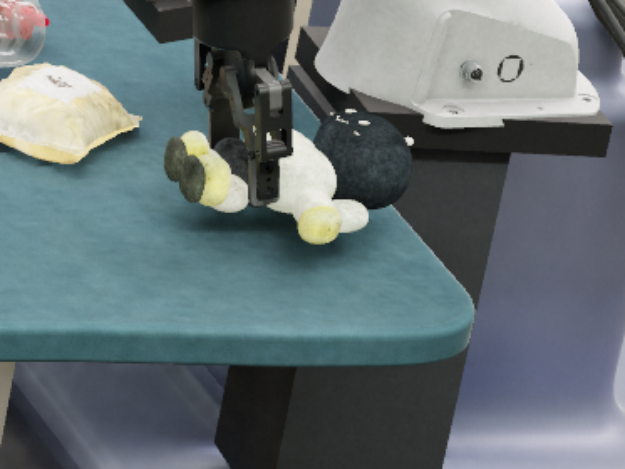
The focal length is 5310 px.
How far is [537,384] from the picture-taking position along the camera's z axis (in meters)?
4.47

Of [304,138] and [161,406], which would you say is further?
[161,406]

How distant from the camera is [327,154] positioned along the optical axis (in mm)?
3839

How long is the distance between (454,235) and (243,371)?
231 millimetres

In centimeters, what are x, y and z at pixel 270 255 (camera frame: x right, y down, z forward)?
(-3.0, 1.5, 381.5)

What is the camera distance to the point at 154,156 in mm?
3948

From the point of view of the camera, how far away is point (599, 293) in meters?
4.45

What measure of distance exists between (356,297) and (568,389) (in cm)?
73.9

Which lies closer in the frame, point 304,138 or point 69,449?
point 304,138

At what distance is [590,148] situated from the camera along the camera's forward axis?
4.12 metres

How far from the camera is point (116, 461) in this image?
428.7 centimetres

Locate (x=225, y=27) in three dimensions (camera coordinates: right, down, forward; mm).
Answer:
(-61, -146, 3746)

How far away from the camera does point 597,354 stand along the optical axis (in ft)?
14.70

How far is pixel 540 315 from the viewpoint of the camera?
444.0 cm

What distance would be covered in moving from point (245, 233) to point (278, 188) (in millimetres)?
58

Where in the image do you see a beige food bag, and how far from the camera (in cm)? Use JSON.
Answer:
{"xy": [62, 119], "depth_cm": 389.7}

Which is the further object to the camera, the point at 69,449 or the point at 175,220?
the point at 69,449

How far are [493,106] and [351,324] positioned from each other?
413mm
